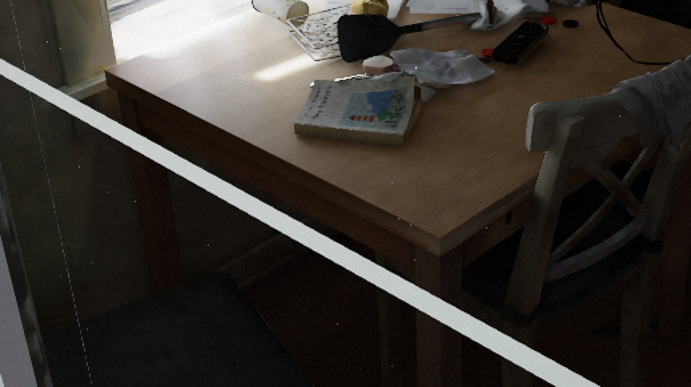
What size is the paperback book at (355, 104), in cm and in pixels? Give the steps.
Physical size ≈ 20.2 cm
Edge pixels: (307, 99), (419, 112)
Apparent size = √((419 − 307)² + (112 − 99)²) = 113 px
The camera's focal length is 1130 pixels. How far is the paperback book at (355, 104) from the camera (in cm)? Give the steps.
Depth = focal length × physical size ÷ apparent size = 1130 × 20.2 ÷ 113 = 202.0 cm
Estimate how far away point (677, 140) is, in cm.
176.8
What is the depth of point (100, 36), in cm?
224.5
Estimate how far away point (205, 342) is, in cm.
190.3
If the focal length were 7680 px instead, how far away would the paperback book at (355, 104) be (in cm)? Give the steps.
Depth = focal length × physical size ÷ apparent size = 7680 × 20.2 ÷ 113 = 1372.9 cm
